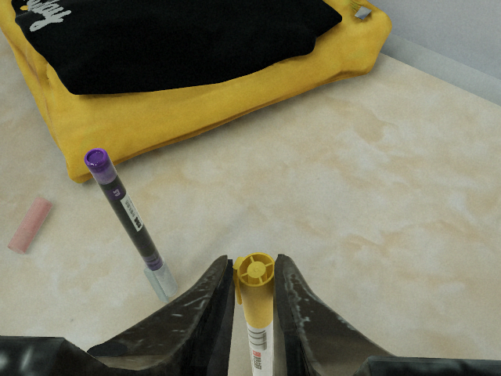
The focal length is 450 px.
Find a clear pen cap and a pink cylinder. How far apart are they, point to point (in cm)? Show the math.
Clear pen cap: pixel (163, 285), depth ≈ 28.0 cm
Pink cylinder: pixel (38, 206), depth ≈ 32.8 cm
Offset in the image plane ≈ 11.1 cm
Depth offset = 32.8 - 28.0 = 4.8 cm
Straight-line distance = sqrt(offset in the image plane^2 + depth offset^2) = sqrt(11.1^2 + 4.8^2) = 12.1 cm
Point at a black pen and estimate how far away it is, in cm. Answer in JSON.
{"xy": [102, 158], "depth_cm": 18.4}
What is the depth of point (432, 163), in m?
0.339
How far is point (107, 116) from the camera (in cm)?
31.0
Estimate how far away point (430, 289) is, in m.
0.287
